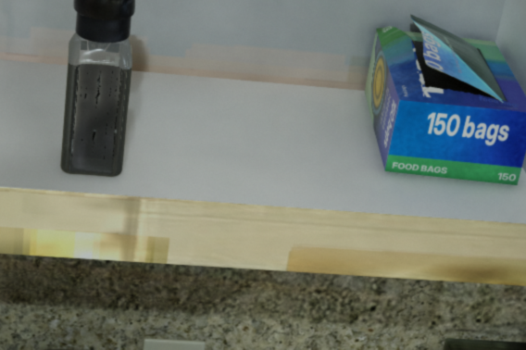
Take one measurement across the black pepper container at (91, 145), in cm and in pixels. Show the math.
Physical span ≈ 5.4 cm
Edges: (65, 102), (127, 107)
Span in the image = √((127 - 65)² + (107 - 102)²) = 62 px
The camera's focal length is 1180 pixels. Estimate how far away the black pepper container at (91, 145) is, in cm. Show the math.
Depth = focal length · physical span / span in the image = 1180 · 5.4 / 62 = 102.8 cm
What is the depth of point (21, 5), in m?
1.232
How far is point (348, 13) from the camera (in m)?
1.273
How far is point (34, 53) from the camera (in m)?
1.257
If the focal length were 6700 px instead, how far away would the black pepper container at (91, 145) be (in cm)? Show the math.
Depth = focal length · physical span / span in the image = 6700 · 5.4 / 62 = 583.5 cm
